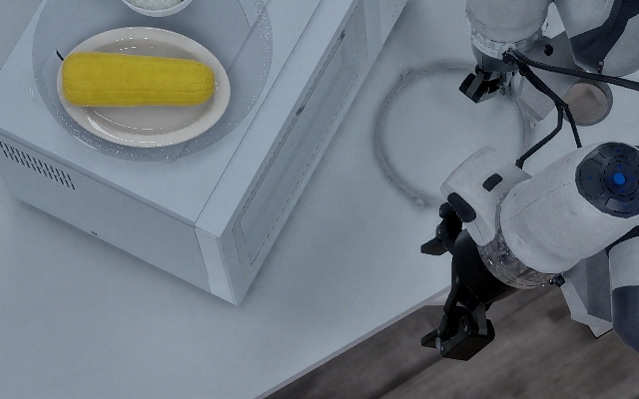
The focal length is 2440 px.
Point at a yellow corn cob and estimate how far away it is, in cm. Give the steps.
Location: (89, 84)
Opposite edges: (61, 79), (214, 79)
Apparent span = 214 − 61 = 153 px
Actual span ≈ 15.7 cm
Depth = focal length × actual span / apparent span = 2440 × 15.7 / 153 = 250.4 cm
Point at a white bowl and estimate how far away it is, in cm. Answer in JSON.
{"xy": [175, 10], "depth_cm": 253.9}
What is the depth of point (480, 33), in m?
2.596
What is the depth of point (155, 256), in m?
2.714
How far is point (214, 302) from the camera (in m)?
2.757
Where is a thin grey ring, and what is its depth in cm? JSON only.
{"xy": [404, 75], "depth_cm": 282.2}
